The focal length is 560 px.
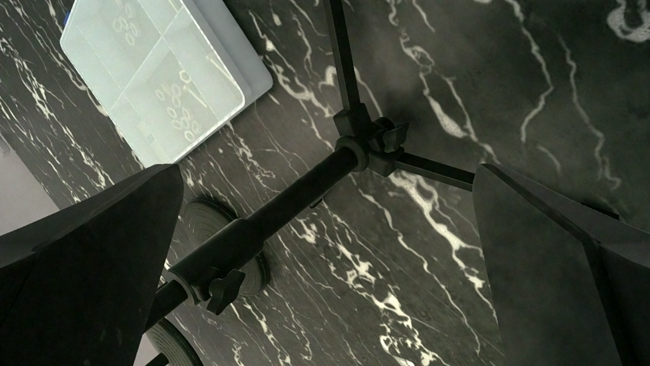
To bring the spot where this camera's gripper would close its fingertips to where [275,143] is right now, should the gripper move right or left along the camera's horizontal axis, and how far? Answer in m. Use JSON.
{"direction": "left", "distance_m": 0.037}

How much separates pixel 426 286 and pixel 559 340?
28.5 cm

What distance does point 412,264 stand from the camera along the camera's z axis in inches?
14.91

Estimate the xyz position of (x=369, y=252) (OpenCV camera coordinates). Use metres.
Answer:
(0.032, 0.050, 0.404)

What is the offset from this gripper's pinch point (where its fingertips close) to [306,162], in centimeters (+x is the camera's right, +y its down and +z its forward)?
(-1.4, -0.8, 25.4)

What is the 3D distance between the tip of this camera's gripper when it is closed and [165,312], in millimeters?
113

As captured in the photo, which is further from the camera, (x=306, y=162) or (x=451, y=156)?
(x=306, y=162)

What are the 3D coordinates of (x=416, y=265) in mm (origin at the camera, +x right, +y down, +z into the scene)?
(62, 56, 377)

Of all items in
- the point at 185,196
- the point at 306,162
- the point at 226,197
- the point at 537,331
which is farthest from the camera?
the point at 185,196

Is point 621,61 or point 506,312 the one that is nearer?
point 506,312

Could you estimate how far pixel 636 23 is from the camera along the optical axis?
0.213 metres

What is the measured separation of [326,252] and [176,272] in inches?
9.03

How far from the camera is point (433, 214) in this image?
341 mm

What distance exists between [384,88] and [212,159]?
0.715 feet

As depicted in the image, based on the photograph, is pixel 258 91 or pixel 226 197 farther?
pixel 226 197

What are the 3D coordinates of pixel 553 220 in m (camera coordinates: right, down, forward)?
(0.041, 0.007, 0.101)

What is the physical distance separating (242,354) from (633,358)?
2.155 ft

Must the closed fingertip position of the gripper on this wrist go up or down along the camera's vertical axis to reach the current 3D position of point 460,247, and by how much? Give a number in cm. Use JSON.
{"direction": "down", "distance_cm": 4.5}

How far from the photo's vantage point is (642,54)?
21.8 cm

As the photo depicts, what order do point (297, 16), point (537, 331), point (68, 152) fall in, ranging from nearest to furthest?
point (537, 331), point (297, 16), point (68, 152)

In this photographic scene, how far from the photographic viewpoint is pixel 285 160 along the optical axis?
0.413m

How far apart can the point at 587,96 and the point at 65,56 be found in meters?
0.515

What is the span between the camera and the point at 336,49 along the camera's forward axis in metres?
0.284

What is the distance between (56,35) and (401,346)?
1.464 ft

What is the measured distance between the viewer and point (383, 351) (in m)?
0.465

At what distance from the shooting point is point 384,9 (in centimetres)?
28.6

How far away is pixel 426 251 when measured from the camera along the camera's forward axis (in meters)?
0.362
